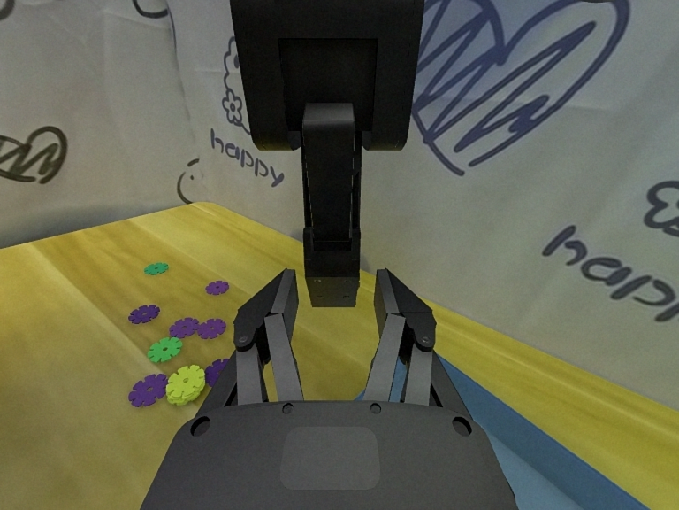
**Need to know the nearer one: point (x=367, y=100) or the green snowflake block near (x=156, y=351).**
Point (x=367, y=100).

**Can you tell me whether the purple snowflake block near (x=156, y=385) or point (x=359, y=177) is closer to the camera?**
Point (x=359, y=177).

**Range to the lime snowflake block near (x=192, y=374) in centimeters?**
24.9 cm.

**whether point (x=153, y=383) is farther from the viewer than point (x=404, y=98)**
Yes.

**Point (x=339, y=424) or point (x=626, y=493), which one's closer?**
Point (x=339, y=424).

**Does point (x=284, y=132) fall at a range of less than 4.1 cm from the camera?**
No.

